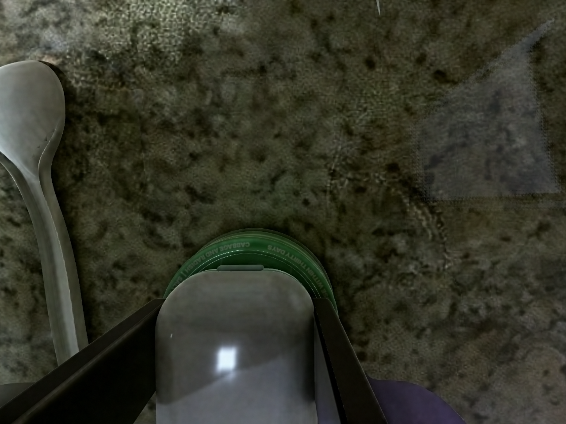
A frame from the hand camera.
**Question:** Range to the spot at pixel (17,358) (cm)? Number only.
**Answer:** 9

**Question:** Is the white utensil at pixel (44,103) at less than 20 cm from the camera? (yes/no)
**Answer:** yes

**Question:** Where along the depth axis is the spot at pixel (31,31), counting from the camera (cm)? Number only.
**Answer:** 9

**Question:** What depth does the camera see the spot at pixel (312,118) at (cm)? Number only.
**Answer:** 9

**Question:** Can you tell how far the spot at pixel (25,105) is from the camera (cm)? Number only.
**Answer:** 7

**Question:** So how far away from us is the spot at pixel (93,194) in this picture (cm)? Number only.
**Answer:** 9

